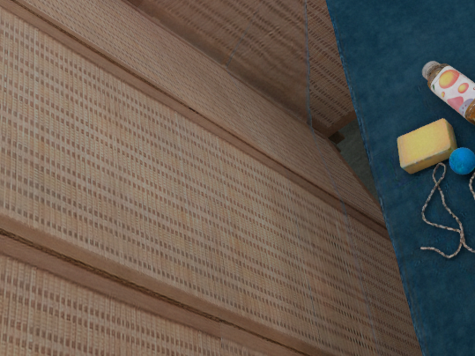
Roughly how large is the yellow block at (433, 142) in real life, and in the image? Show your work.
Physical size ≈ 11.5 cm
Edge pixels: (399, 158), (454, 134)
Size in pixels = √((454 − 399)² + (158 − 134)²) = 60 px
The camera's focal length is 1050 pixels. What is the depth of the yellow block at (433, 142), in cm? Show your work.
Depth = focal length × physical size / size in pixels = 1050 × 11.5 / 60 = 201.2 cm
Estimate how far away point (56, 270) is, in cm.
157.2
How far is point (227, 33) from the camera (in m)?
2.701
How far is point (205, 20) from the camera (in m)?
2.651
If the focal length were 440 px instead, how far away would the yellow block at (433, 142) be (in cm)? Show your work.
Depth = focal length × physical size / size in pixels = 440 × 11.5 / 60 = 84.3 cm
